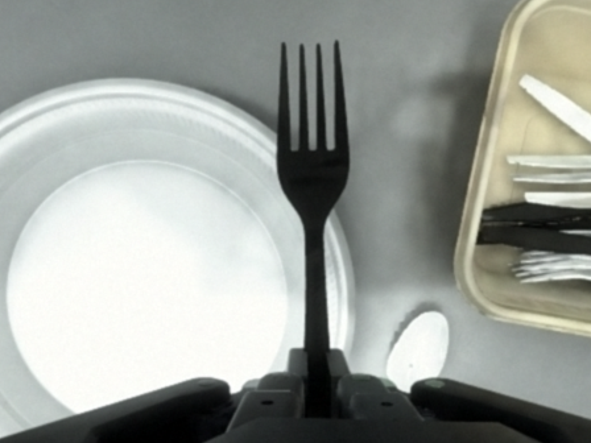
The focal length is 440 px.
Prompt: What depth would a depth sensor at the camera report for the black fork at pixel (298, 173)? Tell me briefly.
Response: 17.1 cm, roughly.

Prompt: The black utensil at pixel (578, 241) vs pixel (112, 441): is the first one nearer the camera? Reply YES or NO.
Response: NO.

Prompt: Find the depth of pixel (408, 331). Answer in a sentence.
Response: Pixel (408, 331) sits about 24.1 cm away.

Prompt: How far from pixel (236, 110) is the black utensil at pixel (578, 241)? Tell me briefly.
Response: Around 19.1 cm.

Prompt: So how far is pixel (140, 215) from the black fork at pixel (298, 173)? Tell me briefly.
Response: About 11.5 cm apart.

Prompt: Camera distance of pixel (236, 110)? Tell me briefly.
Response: Estimated at 22.7 cm.

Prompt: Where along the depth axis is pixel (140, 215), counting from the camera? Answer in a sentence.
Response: Its depth is about 24.6 cm.

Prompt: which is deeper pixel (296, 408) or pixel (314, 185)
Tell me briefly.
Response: Looks like pixel (314, 185).

